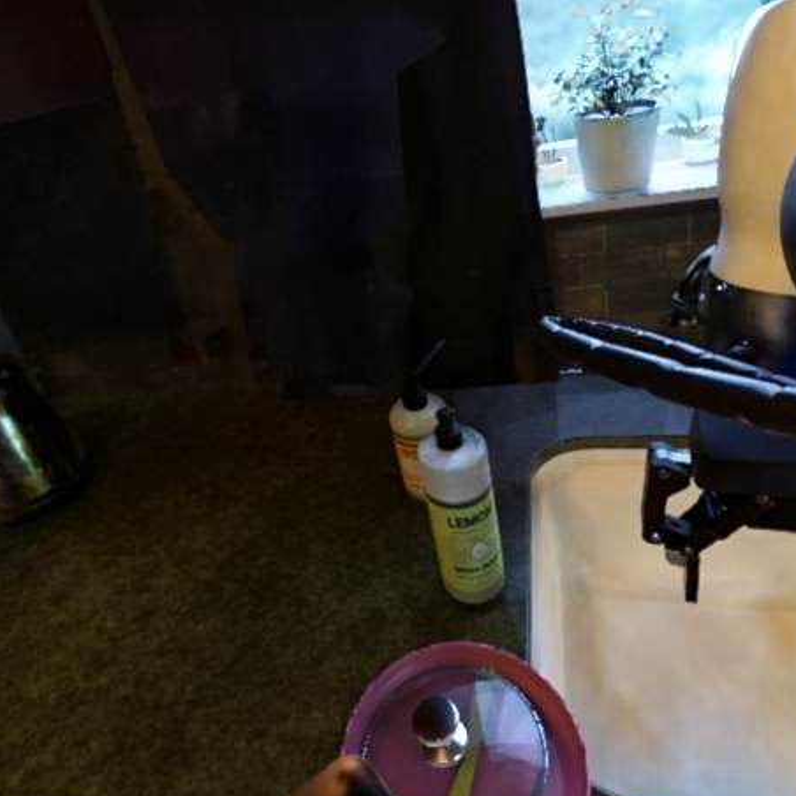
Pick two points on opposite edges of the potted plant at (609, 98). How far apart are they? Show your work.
Physical size: about 12.6 cm
Edge pixels: (553, 83), (659, 113)
Size in the image = sqrt((659 - 553)^2 + (113 - 83)^2) = 110 px
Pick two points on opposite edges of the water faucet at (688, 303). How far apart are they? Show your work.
Physical size: about 6.5 cm
Edge pixels: (686, 330), (693, 262)
Size in the image = sqrt((693 - 686)^2 + (330 - 262)^2) = 68 px
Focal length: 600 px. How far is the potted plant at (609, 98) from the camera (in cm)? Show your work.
Distance from the camera = focal length * physical size / size in the image = 600 * 12.6 / 110 = 68.7 cm
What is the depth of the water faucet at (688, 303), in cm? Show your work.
Distance from the camera = focal length * physical size / size in the image = 600 * 6.5 / 68 = 57.4 cm
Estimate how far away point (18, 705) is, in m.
0.595
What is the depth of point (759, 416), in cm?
14.5
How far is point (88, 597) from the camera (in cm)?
70.1
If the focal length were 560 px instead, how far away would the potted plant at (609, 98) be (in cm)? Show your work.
Distance from the camera = focal length * physical size / size in the image = 560 * 12.6 / 110 = 64.1 cm
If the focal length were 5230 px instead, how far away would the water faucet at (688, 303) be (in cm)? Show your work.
Distance from the camera = focal length * physical size / size in the image = 5230 * 6.5 / 68 = 499.9 cm
